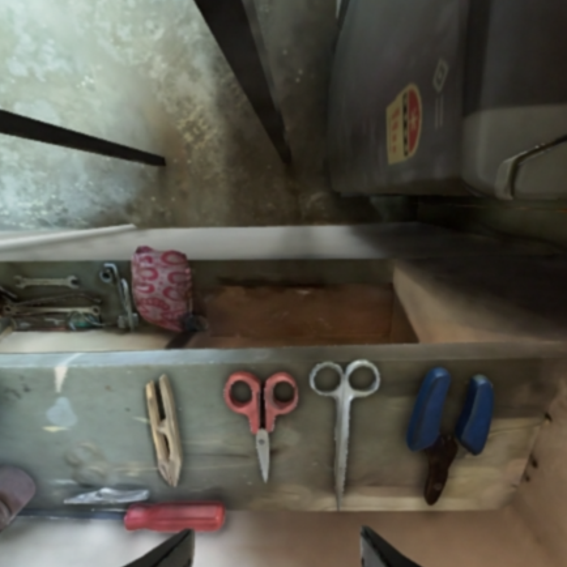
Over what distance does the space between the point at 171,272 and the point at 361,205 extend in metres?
1.130

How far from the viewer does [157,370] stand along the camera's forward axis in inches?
10.29

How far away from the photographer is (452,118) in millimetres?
279

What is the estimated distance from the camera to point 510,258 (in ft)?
2.024

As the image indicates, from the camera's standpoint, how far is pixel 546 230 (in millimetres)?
692

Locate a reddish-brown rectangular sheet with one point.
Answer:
(248,305)

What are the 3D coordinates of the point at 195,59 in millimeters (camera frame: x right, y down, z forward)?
(-388, -994, 1397)

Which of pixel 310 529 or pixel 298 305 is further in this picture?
pixel 298 305

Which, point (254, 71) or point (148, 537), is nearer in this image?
point (148, 537)

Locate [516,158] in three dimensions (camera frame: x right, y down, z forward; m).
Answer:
(0.195, -0.103, 0.242)

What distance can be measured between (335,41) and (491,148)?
56.48 inches

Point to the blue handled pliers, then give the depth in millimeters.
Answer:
[434, 446], 254 millimeters

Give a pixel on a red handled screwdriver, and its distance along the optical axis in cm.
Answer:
[207, 514], 28.1 cm

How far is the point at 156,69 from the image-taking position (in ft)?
4.655

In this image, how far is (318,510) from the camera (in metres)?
0.299

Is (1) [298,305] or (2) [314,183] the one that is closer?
(1) [298,305]

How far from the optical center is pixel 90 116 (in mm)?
1491

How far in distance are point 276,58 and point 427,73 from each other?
131.8 centimetres

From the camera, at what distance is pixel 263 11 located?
133.1cm

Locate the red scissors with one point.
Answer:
[263, 443]

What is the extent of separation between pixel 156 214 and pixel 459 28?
157.3cm
